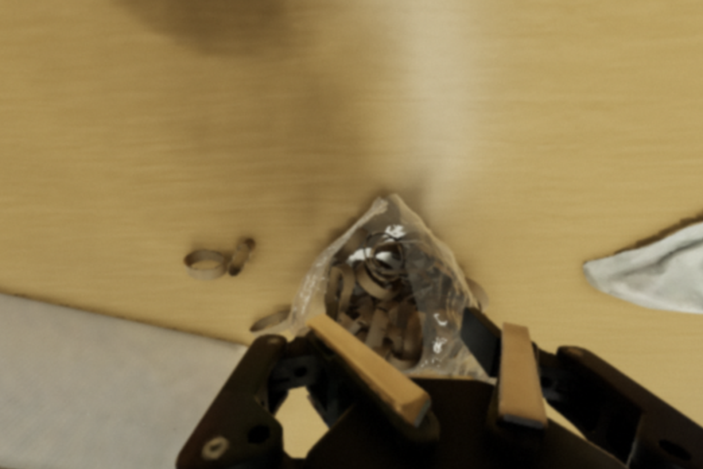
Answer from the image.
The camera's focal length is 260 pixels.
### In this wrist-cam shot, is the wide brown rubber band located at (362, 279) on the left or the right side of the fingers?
left

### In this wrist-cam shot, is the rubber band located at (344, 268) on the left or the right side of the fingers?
left

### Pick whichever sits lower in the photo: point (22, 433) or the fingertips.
point (22, 433)

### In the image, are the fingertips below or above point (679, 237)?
below

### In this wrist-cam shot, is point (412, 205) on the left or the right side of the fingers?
right

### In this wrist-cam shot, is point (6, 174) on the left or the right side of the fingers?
left

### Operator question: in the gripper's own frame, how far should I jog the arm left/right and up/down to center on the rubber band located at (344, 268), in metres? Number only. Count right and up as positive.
(-0.038, 0.012)

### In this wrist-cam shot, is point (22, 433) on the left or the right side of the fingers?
left

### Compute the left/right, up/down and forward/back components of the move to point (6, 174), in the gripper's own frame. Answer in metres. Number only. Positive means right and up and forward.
(-0.342, 0.092, 0.087)

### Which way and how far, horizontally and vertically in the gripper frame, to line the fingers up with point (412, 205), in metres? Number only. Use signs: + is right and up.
(0.023, 0.065)

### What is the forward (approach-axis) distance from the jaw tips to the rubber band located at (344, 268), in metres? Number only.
0.060

